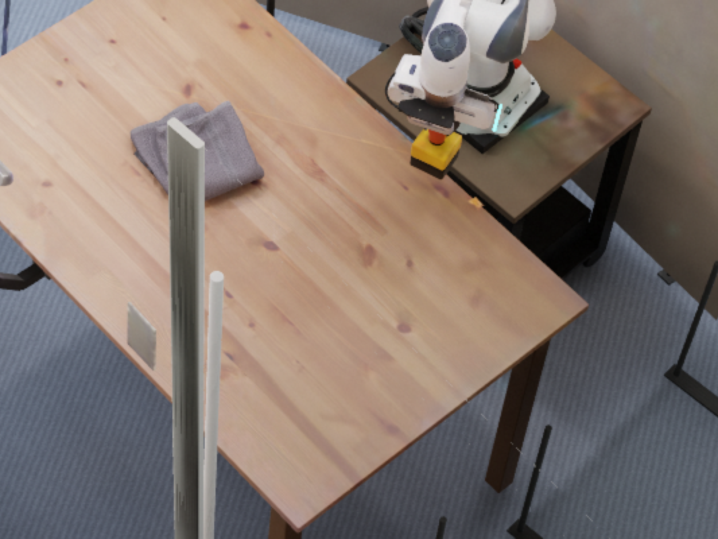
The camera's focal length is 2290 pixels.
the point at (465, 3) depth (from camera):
4.11 m
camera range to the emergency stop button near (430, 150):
4.37 m
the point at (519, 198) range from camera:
4.70 m
